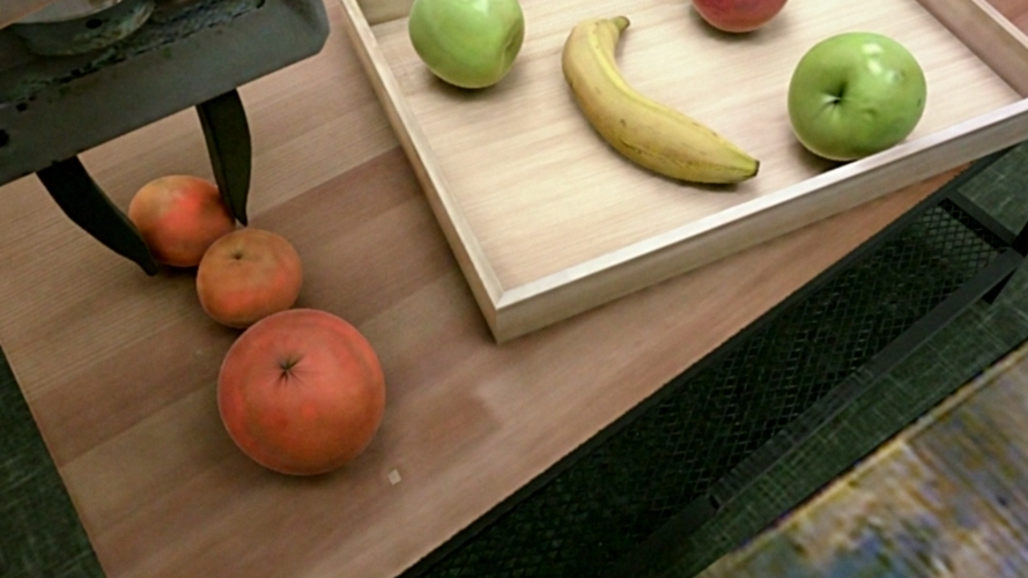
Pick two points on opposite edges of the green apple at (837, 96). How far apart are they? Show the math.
Real span ≈ 8.1 cm
Opposite edges: (787, 96), (926, 96)
Span in the image = 926 - 787 = 139 px
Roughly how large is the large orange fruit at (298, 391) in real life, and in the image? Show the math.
Real span ≈ 7.4 cm
Opposite edges: (217, 391), (385, 391)
Span in the image = 385 - 217 = 168 px
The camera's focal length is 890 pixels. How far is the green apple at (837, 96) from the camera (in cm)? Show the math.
Distance = focal length · real span / span in the image = 890 · 8.1 / 139 = 51.9 cm
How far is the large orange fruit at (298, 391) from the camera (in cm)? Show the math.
Distance = focal length · real span / span in the image = 890 · 7.4 / 168 = 39.2 cm
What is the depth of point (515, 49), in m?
0.585
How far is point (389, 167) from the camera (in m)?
0.560
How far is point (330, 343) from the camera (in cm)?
40.4
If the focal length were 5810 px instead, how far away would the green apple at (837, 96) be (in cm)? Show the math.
Distance = focal length · real span / span in the image = 5810 · 8.1 / 139 = 338.6 cm
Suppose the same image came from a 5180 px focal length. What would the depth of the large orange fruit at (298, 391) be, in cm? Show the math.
Distance = focal length · real span / span in the image = 5180 · 7.4 / 168 = 228.2 cm
